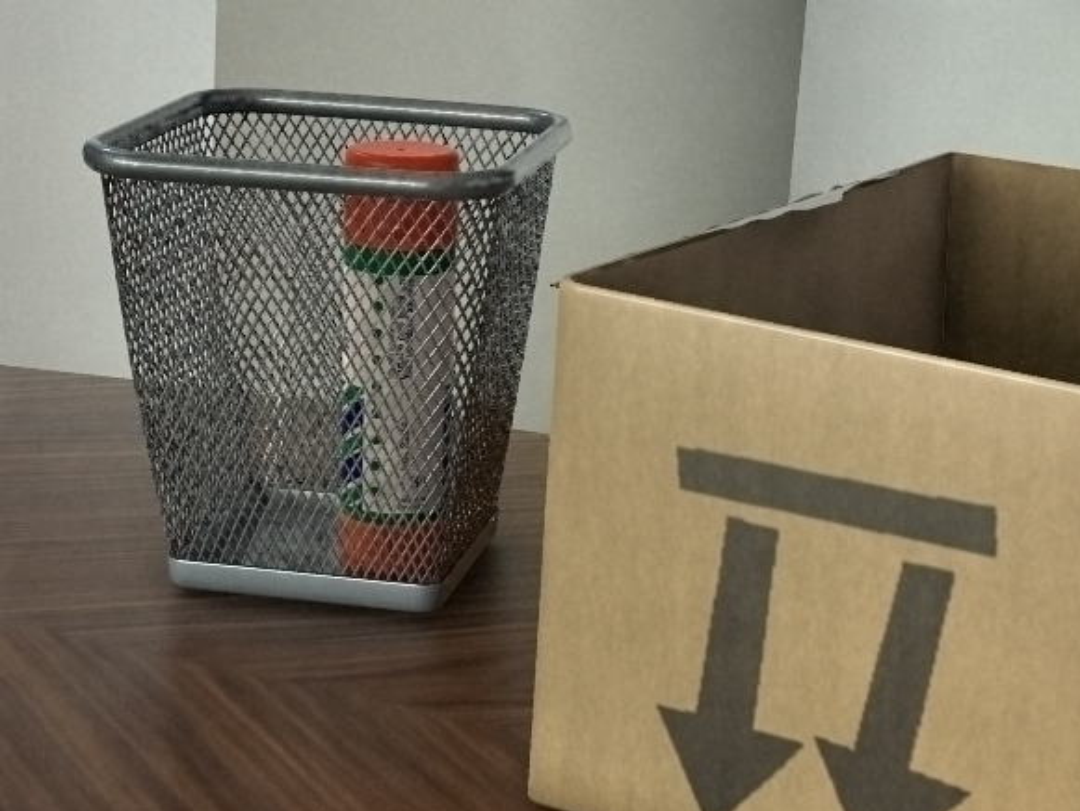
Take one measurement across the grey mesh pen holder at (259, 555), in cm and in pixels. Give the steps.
Actual size ~ 9.8 cm
Edges: (124, 330), (521, 363)
Apparent size = sqrt((521 - 124)**2 + (363 - 330)**2) = 398 px
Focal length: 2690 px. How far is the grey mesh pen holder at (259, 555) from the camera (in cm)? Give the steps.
Depth = focal length * actual size / apparent size = 2690 * 9.8 / 398 = 66.2 cm
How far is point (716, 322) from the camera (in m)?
0.48
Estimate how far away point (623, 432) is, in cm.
50.1
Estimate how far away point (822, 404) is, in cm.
47.7
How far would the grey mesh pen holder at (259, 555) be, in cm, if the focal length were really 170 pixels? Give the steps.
Depth = focal length * actual size / apparent size = 170 * 9.8 / 398 = 4.2 cm
